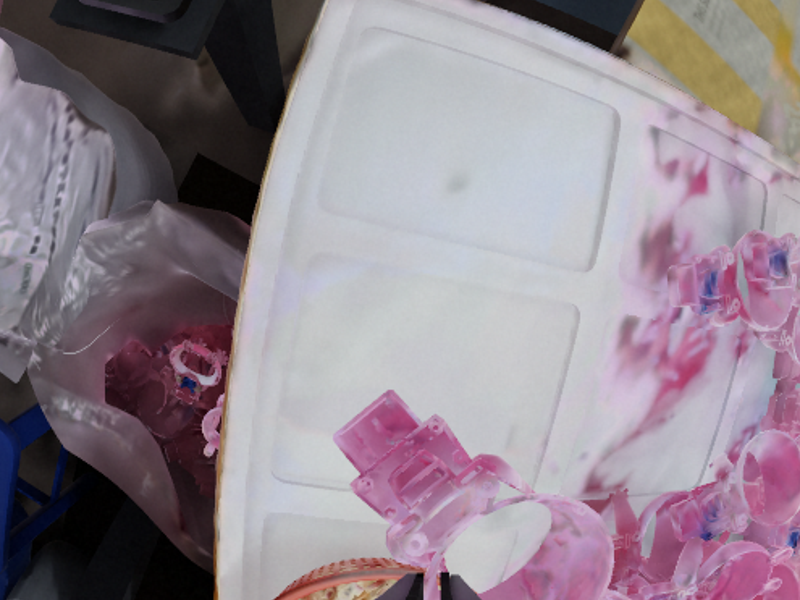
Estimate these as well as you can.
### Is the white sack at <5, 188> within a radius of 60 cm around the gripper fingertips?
Yes.

